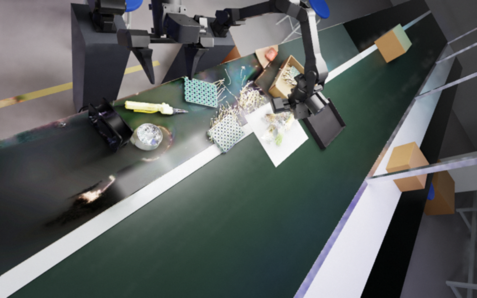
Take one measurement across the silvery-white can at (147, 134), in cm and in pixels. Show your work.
Physical span ≈ 8.0 cm
Endpoints: (144, 123), (151, 149)
Span in the image = √((151 - 144)² + (149 - 123)²) = 27 px
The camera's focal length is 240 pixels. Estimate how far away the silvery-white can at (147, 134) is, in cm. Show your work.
Distance = focal length × physical span / span in the image = 240 × 8.0 / 27 = 71.1 cm
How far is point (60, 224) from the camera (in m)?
0.558
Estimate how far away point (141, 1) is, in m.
1.131
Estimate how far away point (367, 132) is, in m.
1.520
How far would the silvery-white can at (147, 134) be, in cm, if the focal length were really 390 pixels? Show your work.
Distance = focal length × physical span / span in the image = 390 × 8.0 / 27 = 115.6 cm
